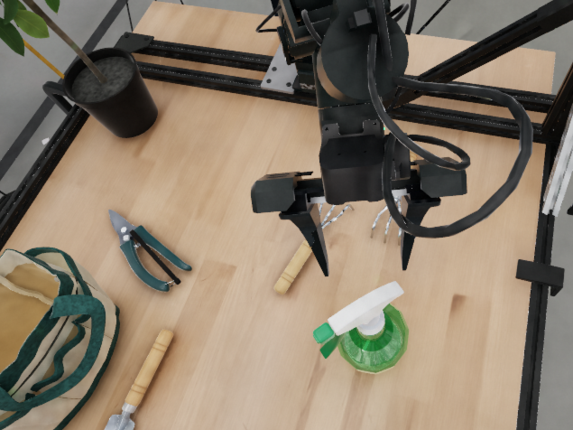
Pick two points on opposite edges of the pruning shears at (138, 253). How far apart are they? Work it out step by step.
Real size ≈ 4.9 cm
Edges: (129, 264), (153, 236)
Apparent size = √((153 − 129)² + (264 − 236)²) = 37 px
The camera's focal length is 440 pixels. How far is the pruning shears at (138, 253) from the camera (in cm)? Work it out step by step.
Distance from the camera = focal length × real size / apparent size = 440 × 4.9 / 37 = 58.3 cm
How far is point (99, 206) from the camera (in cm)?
65.3
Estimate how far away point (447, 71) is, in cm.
55.8
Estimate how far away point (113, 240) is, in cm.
62.4
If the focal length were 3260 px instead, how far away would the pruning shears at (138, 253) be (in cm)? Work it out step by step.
Distance from the camera = focal length × real size / apparent size = 3260 × 4.9 / 37 = 431.7 cm
